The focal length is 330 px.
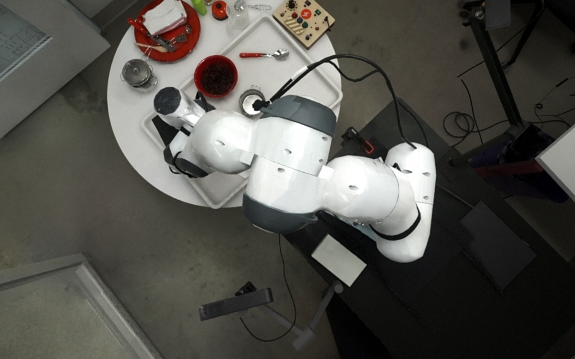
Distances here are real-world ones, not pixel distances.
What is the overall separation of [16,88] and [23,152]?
0.412 m

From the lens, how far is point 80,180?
2.029 m

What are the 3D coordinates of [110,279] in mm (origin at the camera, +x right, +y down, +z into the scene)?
(-1050, 594, 1978)

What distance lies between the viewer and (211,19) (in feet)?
4.293

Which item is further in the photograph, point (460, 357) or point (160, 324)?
point (160, 324)

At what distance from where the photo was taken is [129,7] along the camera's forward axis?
2102 mm

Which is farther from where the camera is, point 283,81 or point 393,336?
point 283,81

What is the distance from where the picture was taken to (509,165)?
144.5 centimetres

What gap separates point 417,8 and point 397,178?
6.326 ft

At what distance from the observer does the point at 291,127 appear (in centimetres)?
47.1

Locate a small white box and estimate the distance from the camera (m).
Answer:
(333, 256), 1.038 m

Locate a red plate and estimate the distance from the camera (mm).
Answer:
(192,22), 1294 mm

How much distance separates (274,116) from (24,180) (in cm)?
222.2

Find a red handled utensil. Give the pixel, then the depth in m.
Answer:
(155, 38), 1.290 m

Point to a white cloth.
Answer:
[168,18]

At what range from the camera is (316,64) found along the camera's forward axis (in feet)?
1.656

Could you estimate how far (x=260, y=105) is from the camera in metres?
0.504

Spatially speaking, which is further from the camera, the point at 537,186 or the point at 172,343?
the point at 172,343

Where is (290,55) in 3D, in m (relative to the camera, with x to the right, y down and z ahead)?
(0.012, -0.478, 1.282)

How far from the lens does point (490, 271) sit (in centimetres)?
105.9

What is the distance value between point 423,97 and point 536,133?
0.614 m
